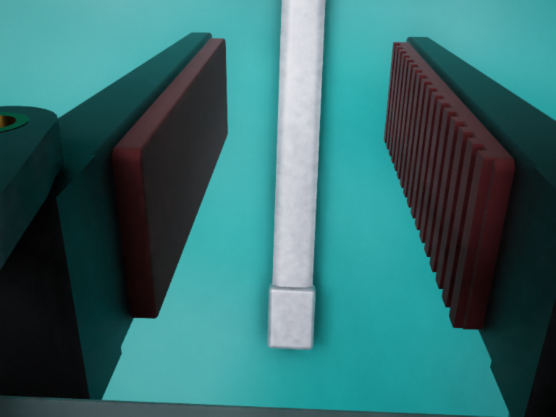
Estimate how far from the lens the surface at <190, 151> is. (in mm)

About 86 millimetres

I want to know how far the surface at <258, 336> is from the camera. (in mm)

About 187 millimetres

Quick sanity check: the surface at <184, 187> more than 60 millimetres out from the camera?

Yes

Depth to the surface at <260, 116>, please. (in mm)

About 175 millimetres

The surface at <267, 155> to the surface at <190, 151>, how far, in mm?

About 92 millimetres

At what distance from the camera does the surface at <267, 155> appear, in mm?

About 177 millimetres

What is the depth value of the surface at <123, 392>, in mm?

About 192 millimetres

